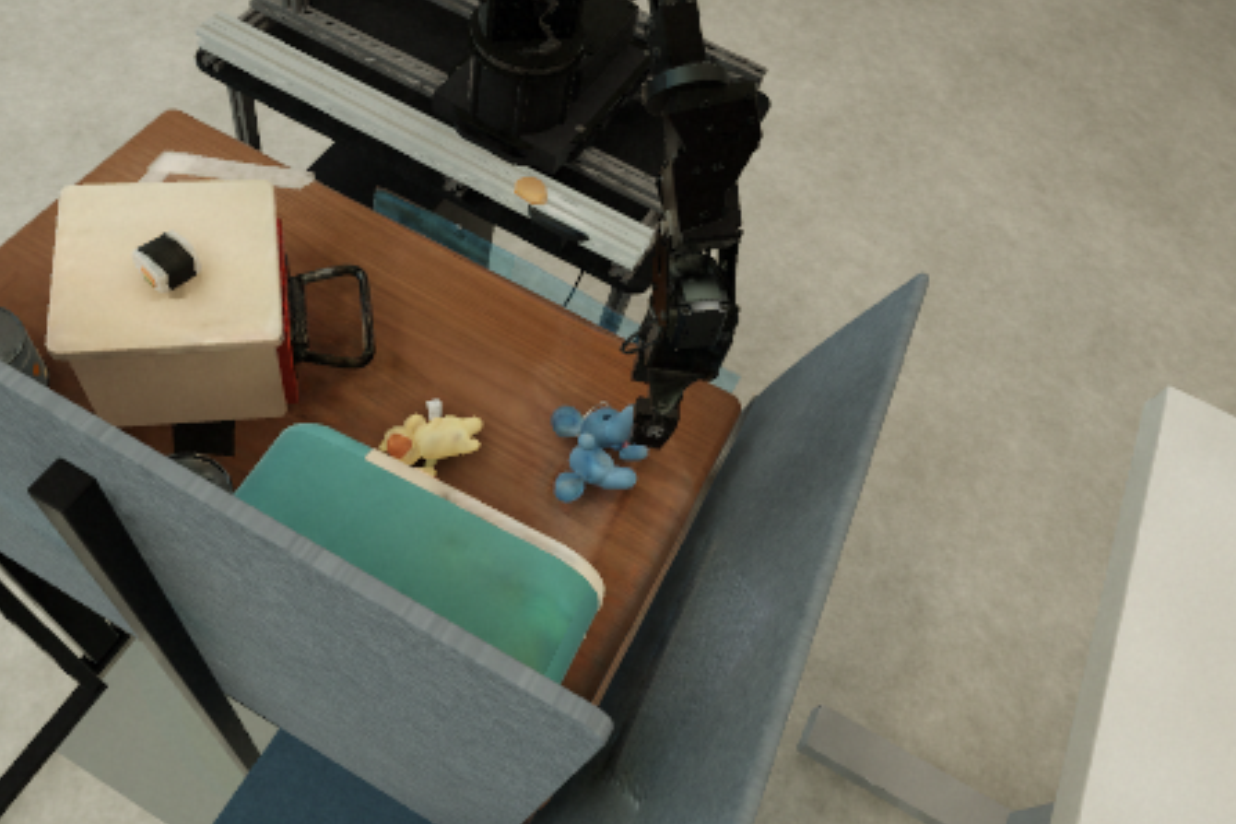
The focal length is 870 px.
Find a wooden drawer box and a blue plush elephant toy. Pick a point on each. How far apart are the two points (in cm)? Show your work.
Wooden drawer box: at (175, 377), depth ≈ 60.3 cm
Blue plush elephant toy: at (595, 429), depth ≈ 66.3 cm
Gap across the image ≈ 29.9 cm
Depth gap = 66.3 - 60.3 = 6.0 cm
Total distance = sqrt(gap across the image^2 + depth gap^2) = sqrt(29.9^2 + 6.0^2) = 30.5 cm
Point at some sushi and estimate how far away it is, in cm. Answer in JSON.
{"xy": [161, 269], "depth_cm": 56.2}
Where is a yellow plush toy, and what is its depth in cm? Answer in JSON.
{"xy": [407, 438], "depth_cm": 63.8}
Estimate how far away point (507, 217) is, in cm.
82.6
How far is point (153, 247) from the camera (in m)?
0.567
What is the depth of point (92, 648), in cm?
114.7
